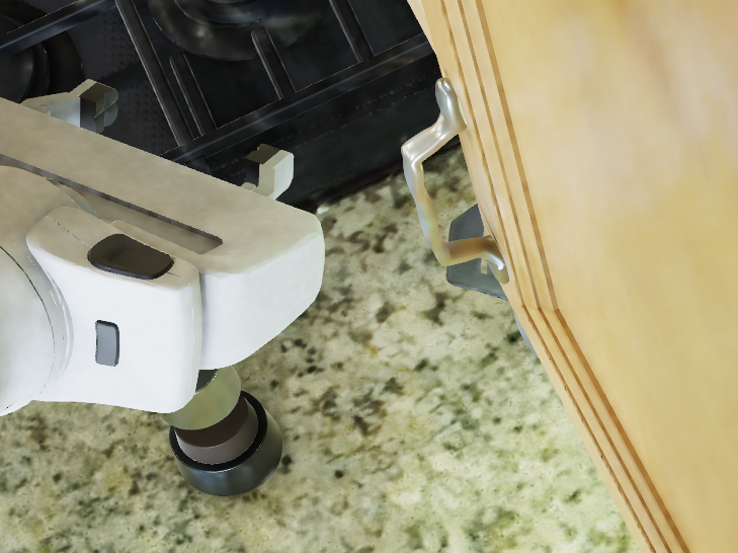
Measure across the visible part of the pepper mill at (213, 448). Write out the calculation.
Physical span ≈ 5.8 cm
Edge pixels: (178, 467), (273, 418)
Span in pixels = √((273 − 178)² + (467 − 418)²) = 107 px
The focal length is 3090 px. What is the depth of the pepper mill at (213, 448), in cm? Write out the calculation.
Depth = focal length × physical span / span in pixels = 3090 × 5.8 / 107 = 167.5 cm
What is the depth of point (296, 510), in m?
1.688
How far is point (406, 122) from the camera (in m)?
1.792
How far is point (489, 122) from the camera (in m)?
0.991
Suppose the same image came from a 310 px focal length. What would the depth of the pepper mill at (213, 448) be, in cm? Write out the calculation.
Depth = focal length × physical span / span in pixels = 310 × 5.8 / 107 = 16.8 cm
